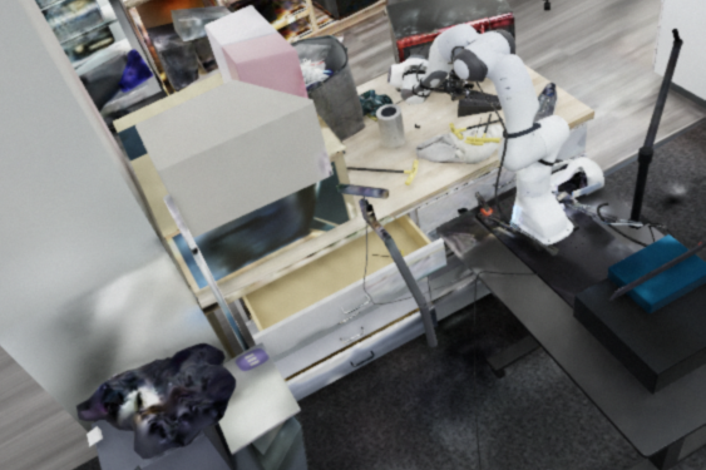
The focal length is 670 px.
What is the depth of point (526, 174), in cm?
225.1
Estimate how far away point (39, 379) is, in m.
2.31
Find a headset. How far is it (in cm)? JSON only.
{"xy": [578, 173], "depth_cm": 249.8}
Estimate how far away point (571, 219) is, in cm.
236.4
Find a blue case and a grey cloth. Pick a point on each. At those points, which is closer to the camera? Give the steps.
Blue case: pixel (680, 272), depth ≈ 198.7 cm
Grey cloth: pixel (434, 144), depth ≈ 265.2 cm
Depths: 198.7 < 265.2
Closer: blue case
